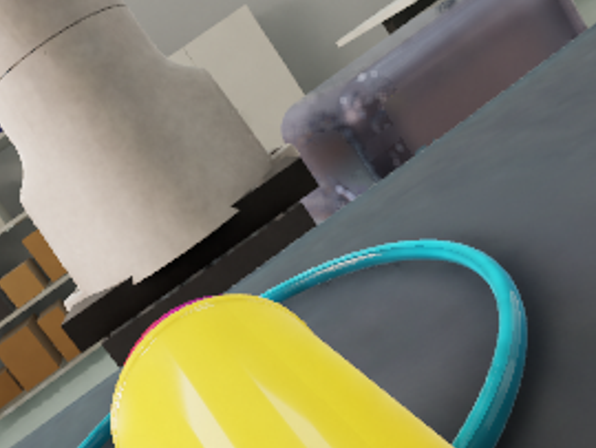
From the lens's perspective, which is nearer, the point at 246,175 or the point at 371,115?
the point at 246,175

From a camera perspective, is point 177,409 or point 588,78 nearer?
point 177,409

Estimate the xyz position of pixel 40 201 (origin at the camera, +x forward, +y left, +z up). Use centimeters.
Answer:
(37.0, 16.0, 1.4)

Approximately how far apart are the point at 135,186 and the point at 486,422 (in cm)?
27.8

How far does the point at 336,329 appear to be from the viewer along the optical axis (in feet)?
0.576

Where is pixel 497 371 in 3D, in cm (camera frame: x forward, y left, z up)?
(11.0, -3.3, -2.5)

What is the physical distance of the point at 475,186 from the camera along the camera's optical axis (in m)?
0.212

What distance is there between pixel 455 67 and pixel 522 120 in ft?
0.772

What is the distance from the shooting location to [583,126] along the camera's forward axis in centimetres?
20.3

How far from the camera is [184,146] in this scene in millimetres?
359

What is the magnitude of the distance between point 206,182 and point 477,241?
21.2cm

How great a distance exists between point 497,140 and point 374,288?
90 mm

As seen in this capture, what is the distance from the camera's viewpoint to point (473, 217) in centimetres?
19.0

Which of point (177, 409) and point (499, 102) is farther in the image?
point (499, 102)

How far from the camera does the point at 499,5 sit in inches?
18.79

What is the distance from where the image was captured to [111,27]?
0.352 metres

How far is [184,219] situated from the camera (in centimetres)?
34.9
